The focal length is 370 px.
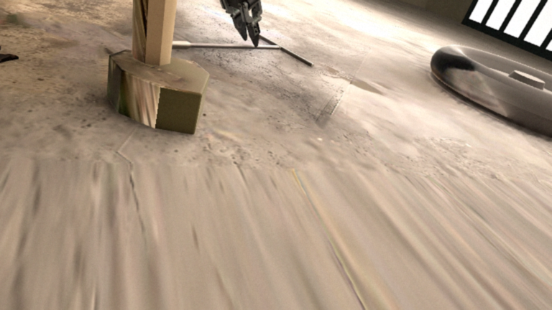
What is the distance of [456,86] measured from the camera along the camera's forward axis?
3.046ft

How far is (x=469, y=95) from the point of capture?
901 mm

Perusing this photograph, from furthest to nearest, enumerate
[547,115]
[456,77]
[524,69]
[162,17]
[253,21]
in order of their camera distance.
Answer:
[524,69], [456,77], [547,115], [253,21], [162,17]

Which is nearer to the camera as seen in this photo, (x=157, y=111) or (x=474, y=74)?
(x=157, y=111)

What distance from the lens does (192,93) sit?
397mm

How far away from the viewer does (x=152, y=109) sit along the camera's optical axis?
15.83 inches

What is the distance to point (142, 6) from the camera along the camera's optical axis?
1.270ft

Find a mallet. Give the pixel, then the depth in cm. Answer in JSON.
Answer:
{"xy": [176, 107], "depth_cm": 40.3}

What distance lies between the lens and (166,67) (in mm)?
435

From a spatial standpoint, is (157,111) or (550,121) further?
(550,121)

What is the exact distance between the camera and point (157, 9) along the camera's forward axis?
0.389 m

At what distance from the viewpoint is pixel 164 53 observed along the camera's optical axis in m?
0.429

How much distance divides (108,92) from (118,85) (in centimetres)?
4.0

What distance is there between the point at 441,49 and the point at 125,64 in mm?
917

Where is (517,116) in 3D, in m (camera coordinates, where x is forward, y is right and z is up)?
(0.841, 0.541, 0.086)

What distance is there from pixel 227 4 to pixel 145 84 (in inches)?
15.15

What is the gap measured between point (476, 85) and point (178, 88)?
0.756 metres

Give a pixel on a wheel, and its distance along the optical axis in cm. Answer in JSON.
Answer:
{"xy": [522, 90], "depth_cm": 82.9}

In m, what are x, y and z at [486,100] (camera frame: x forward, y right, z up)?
(0.869, 0.487, 0.126)
